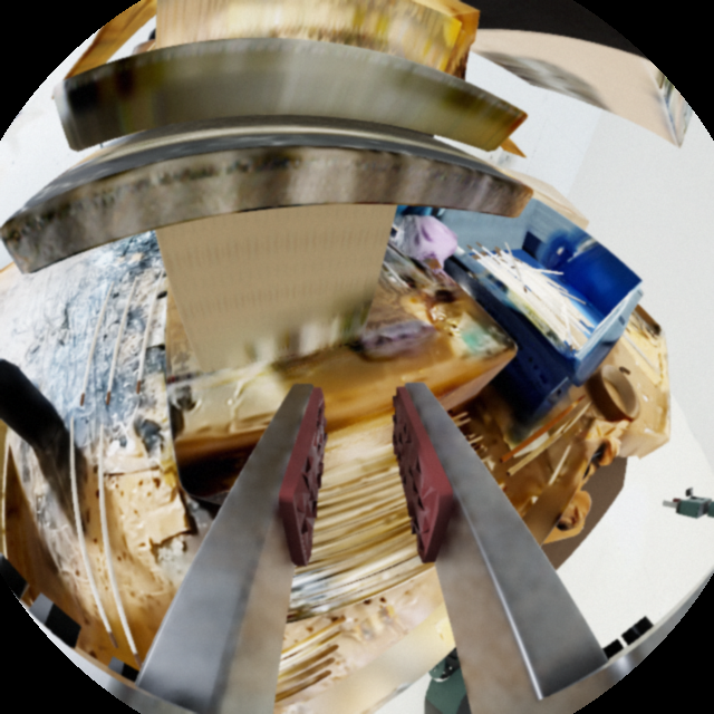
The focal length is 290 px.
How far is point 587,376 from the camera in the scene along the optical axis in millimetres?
215

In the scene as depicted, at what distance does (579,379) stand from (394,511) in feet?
0.690

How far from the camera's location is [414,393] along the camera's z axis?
0.064 metres

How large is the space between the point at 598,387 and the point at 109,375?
57.4 centimetres

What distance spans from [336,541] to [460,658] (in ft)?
0.562

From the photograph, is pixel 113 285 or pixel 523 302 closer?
pixel 523 302

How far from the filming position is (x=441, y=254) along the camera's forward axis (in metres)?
0.236

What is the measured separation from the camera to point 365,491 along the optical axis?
0.622 ft

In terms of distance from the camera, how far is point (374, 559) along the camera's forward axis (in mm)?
159

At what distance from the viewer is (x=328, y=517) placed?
0.174m

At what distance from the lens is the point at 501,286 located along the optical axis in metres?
0.285

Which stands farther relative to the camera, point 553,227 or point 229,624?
point 553,227

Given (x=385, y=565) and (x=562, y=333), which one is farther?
(x=562, y=333)

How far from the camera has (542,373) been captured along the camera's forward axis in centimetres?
27.0

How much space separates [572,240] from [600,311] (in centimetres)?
15.8

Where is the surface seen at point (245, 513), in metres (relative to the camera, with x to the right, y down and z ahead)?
(-0.013, 0.018, 0.028)

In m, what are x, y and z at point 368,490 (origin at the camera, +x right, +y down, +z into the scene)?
(0.008, 0.095, 0.190)
